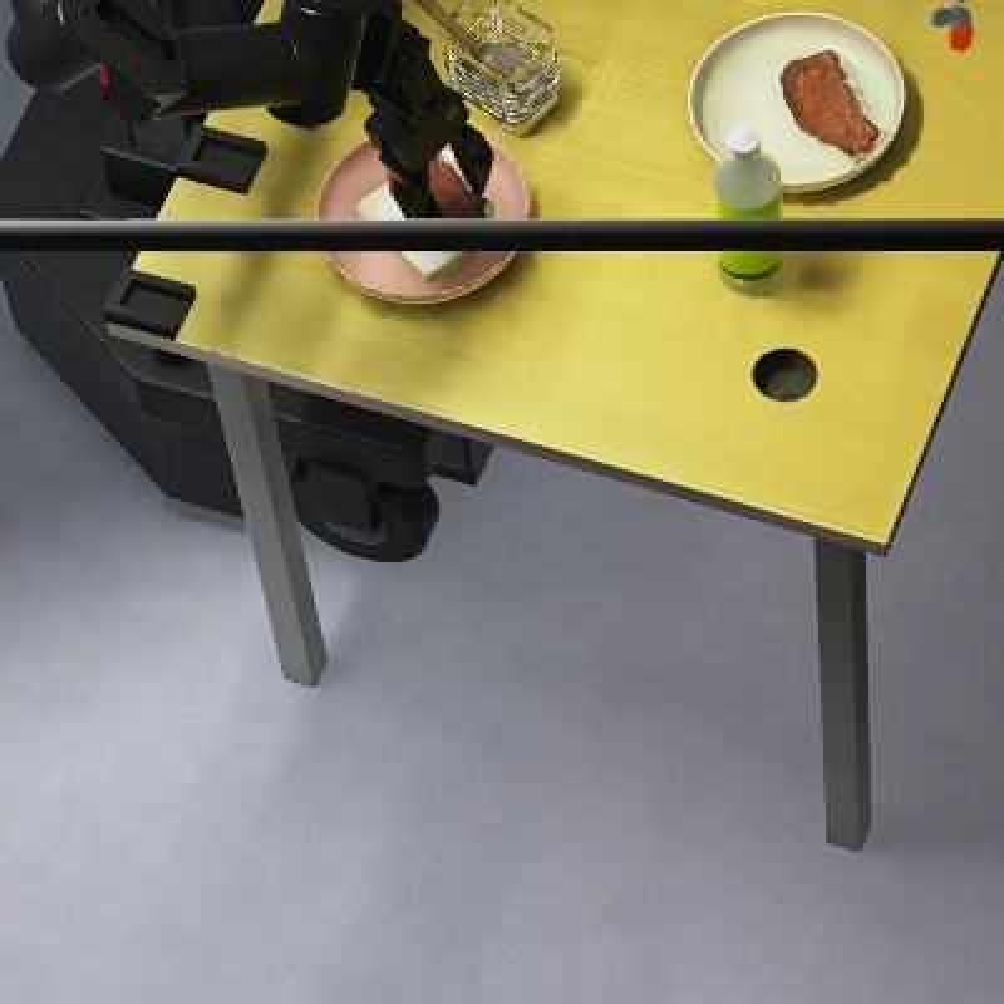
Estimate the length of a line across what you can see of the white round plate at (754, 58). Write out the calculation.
Physical size ~ 20.6 cm
Edge pixels: (703, 58), (893, 138)
Size in pixels = sqrt((893 - 703)**2 + (138 - 58)**2) = 206 px
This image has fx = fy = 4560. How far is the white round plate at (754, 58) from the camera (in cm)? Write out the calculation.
Distance = focal length * physical size / size in pixels = 4560 * 20.6 / 206 = 456.0 cm
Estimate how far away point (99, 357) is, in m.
5.051
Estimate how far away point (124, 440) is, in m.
5.204
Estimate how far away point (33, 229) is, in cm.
302.7
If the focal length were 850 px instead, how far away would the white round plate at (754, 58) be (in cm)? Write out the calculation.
Distance = focal length * physical size / size in pixels = 850 * 20.6 / 206 = 85.0 cm
